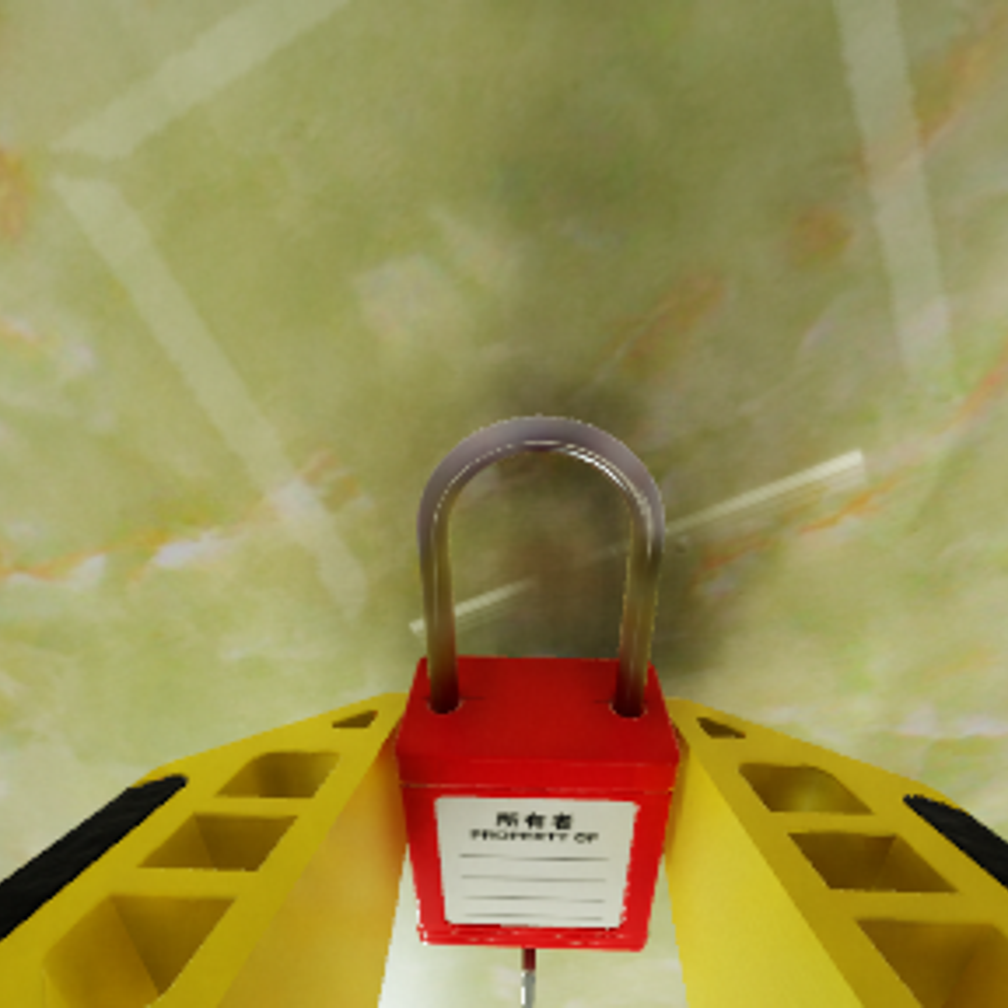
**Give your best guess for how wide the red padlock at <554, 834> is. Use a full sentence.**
The width across the red padlock at <554, 834> works out to 3.7 centimetres.

